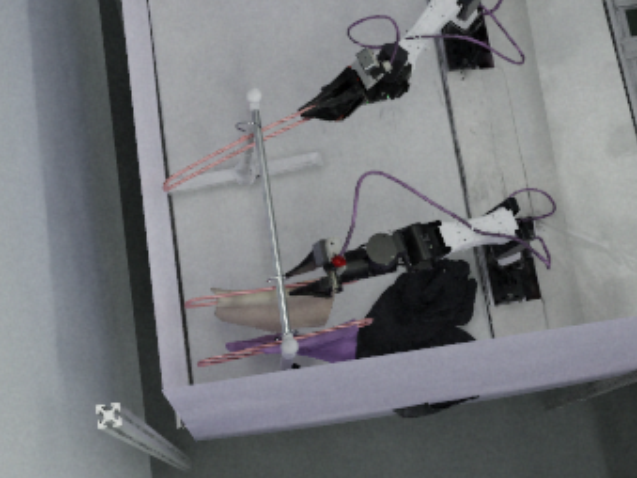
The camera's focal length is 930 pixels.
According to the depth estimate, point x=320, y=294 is 1.76 m from the camera.
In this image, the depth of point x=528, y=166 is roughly 2.34 m.
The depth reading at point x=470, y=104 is 2.38 m.
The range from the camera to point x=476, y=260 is 2.29 m.
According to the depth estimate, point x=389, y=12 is 2.44 m from the camera.
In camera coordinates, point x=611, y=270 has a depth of 2.28 m.
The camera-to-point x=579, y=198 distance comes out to 2.33 m.
